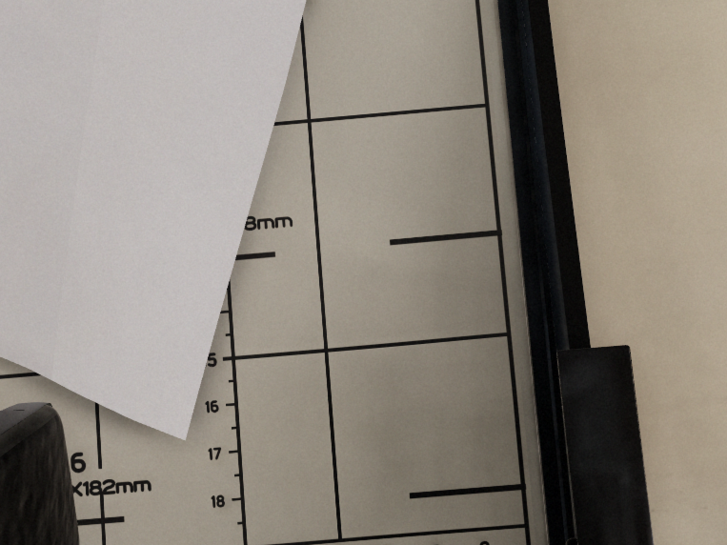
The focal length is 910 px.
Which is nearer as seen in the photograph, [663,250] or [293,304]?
[293,304]

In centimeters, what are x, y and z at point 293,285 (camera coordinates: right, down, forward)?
(-1.5, 0.3, 19.7)

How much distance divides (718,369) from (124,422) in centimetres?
14.2

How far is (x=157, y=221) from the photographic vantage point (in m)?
0.196

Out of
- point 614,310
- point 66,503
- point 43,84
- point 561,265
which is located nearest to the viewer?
point 66,503

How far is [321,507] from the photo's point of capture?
19.2cm

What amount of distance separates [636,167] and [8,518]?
0.597 ft

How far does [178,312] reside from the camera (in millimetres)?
194

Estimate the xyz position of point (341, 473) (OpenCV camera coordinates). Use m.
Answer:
(-0.005, 0.042, 0.193)

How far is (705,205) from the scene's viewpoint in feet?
0.744

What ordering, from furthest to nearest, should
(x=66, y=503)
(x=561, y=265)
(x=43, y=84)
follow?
(x=43, y=84) → (x=561, y=265) → (x=66, y=503)

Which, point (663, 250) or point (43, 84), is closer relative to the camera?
point (43, 84)

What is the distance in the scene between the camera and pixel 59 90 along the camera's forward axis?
0.201 m

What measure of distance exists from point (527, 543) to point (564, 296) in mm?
53

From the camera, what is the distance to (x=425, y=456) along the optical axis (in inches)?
7.55

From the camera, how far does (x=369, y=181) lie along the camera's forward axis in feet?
0.648

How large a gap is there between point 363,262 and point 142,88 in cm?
6.1

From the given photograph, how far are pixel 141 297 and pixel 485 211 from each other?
76mm

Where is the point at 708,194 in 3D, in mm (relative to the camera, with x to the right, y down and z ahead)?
(87, -20, 227)

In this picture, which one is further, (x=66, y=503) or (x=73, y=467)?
(x=73, y=467)

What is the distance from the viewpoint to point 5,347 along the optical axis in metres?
0.196

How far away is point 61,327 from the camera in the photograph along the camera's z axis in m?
0.195
